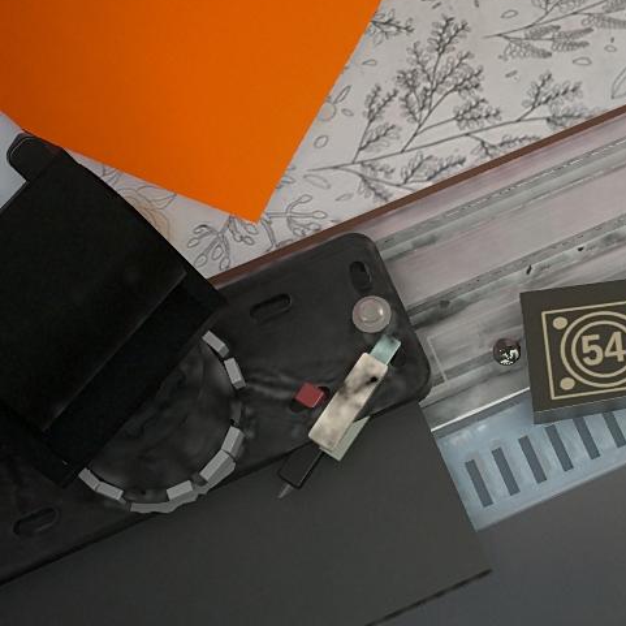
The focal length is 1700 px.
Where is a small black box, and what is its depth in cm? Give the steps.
Location: (616, 357)
Opposite edges: (600, 282), (616, 411)
Apparent span = sqrt((616 - 600)**2 + (411 - 282)**2) = 130 px
Physical span ~ 4.8 cm
Depth = focal length * physical span / apparent span = 1700 * 4.8 / 130 = 62.8 cm
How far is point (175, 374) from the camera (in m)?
0.57
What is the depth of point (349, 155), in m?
0.69
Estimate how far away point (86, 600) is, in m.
0.62
